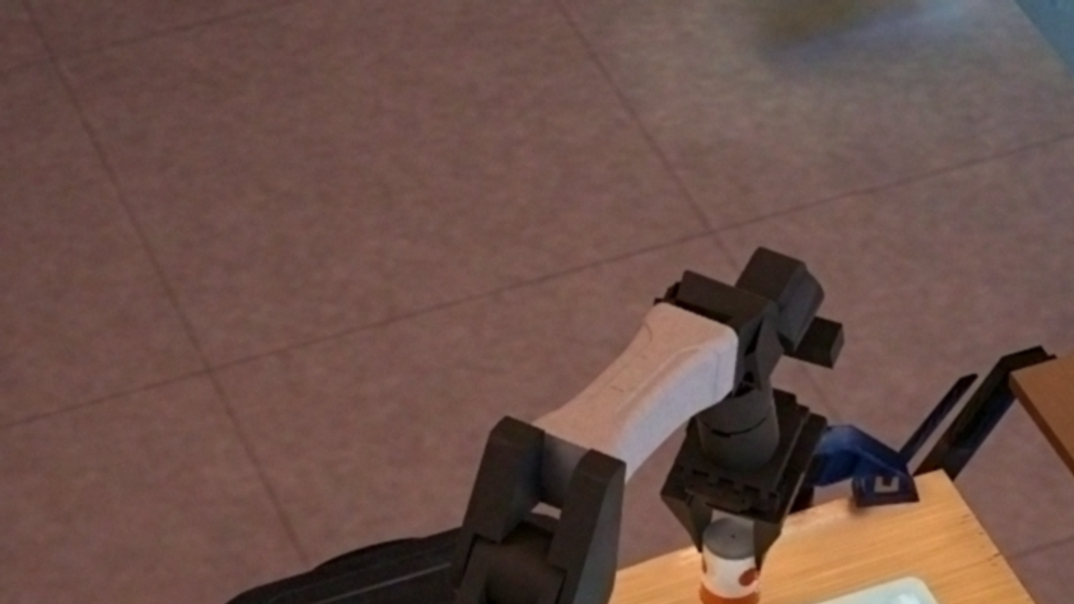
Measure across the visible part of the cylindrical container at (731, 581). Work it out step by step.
Physical size ≈ 4.5 cm
Edges: (700, 579), (760, 583)
Apparent size = √((760 - 700)² + (583 - 579)²) = 60 px
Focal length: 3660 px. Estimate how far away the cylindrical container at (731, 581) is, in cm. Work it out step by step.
Distance from the camera = focal length · physical size / apparent size = 3660 · 4.5 / 60 = 274.5 cm
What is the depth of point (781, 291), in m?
2.581
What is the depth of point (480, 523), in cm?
236.2
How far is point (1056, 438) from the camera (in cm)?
282.5
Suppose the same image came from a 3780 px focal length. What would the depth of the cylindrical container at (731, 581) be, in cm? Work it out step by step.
Distance from the camera = focal length · physical size / apparent size = 3780 · 4.5 / 60 = 283.5 cm
